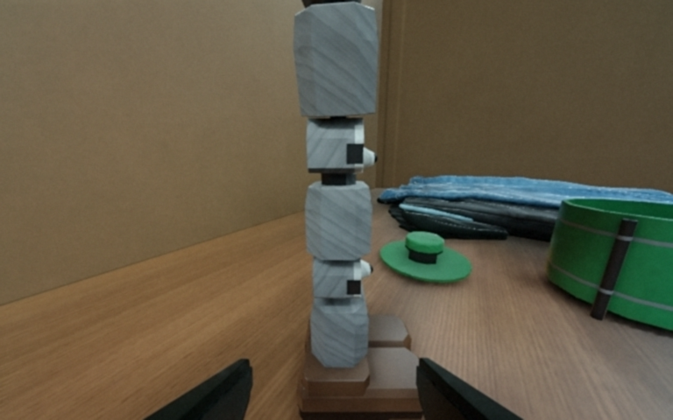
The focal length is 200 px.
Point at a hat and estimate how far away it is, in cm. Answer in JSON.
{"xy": [402, 255], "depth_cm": 22.9}
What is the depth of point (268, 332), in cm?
13.7
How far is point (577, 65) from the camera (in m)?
0.534
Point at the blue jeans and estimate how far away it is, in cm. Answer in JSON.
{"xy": [448, 191], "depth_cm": 41.2}
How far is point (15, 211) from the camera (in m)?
0.165
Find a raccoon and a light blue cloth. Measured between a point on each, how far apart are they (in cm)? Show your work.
Raccoon: at (335, 291), depth ≈ 8.3 cm
Light blue cloth: at (451, 216), depth ≈ 32.8 cm
Offset in the image plane ≈ 19.1 cm
Depth offset = 32.8 - 8.3 = 24.5 cm
Straight-line distance = √(offset in the image plane² + depth offset²) = √(19.1² + 24.5²) = 31.1 cm
